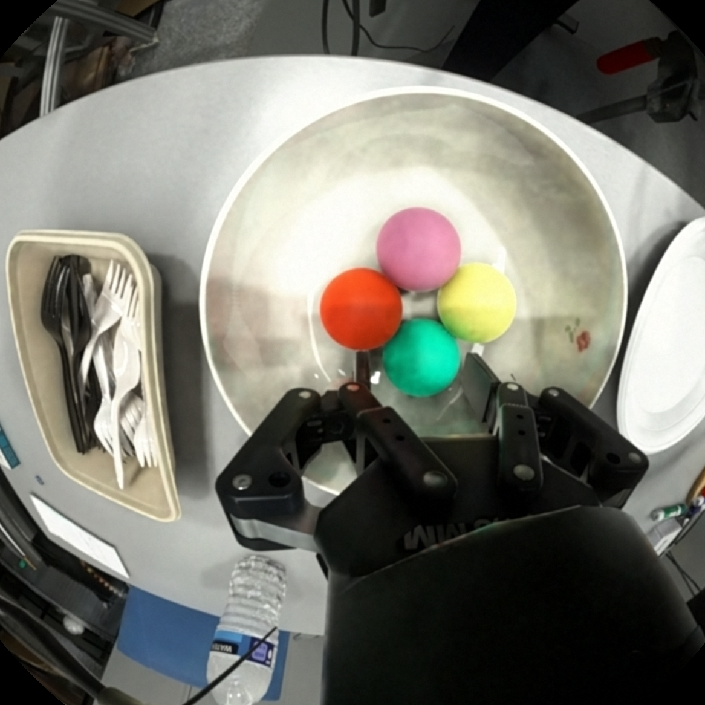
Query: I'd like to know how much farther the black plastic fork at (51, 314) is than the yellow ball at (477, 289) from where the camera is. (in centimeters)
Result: 2.4 centimetres
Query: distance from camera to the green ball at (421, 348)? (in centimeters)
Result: 14.1 centimetres
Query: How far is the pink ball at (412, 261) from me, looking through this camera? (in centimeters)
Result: 12.3 centimetres
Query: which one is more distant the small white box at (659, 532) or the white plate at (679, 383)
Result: the small white box
